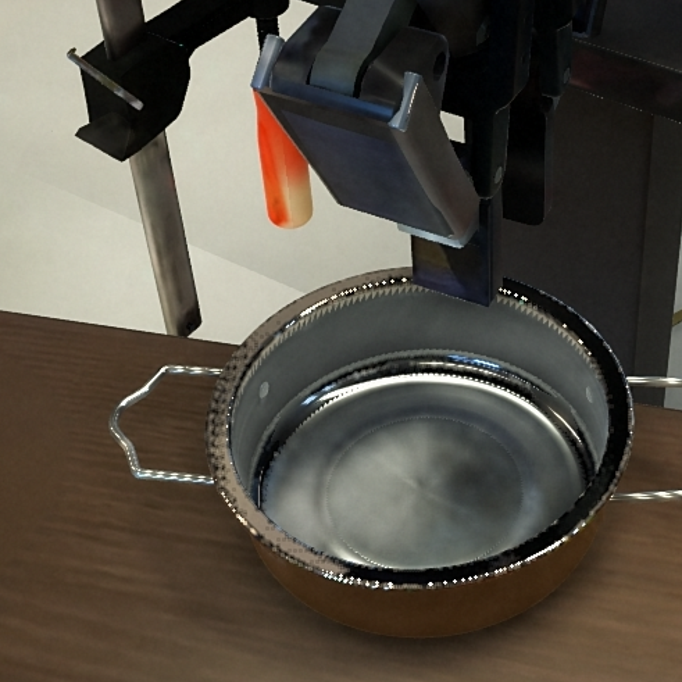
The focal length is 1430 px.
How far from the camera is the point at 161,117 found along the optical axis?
1.826 ft

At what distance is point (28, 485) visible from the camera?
1.214 ft

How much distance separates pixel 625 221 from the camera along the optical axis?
1.878 feet

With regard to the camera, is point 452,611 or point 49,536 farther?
point 49,536

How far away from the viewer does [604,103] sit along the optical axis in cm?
54.0

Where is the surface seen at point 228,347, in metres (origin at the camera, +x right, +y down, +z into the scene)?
(-0.031, 0.002, 0.398)

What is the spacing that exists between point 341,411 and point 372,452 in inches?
0.66

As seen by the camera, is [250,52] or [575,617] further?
[250,52]

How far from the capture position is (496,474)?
0.357m

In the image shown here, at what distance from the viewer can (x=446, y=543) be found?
343 mm

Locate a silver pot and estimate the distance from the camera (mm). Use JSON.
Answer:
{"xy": [338, 481], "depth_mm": 360}

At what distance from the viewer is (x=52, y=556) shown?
353mm

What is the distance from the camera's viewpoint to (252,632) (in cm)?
33.3

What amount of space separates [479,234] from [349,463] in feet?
0.229

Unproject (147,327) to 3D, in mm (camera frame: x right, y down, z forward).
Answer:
(-194, -14, 1455)

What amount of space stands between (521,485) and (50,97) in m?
1.502

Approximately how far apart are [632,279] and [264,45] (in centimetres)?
35.1

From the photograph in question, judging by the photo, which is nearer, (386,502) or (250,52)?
(386,502)
